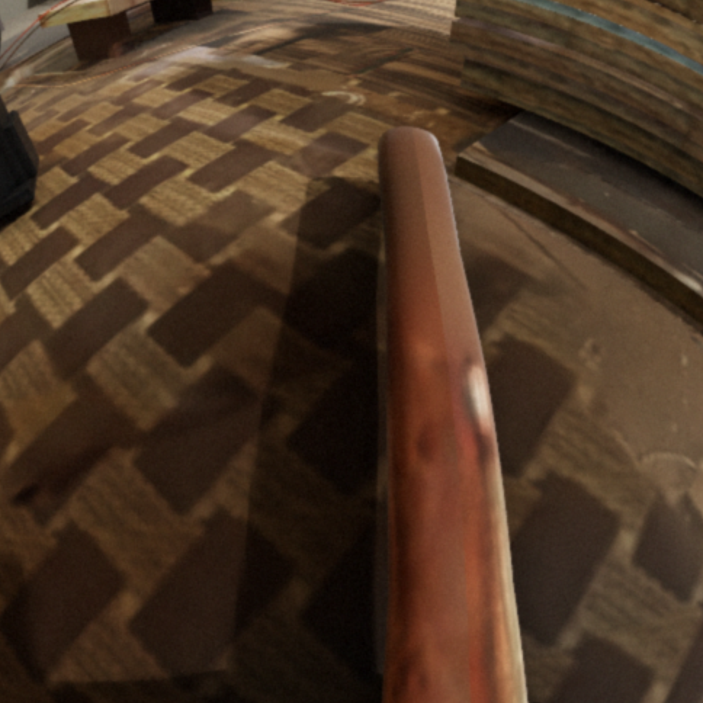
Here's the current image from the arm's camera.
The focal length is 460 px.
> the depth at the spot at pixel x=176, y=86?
31.6cm.
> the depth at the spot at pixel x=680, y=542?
11.7cm.
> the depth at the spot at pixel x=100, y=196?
22.8cm.
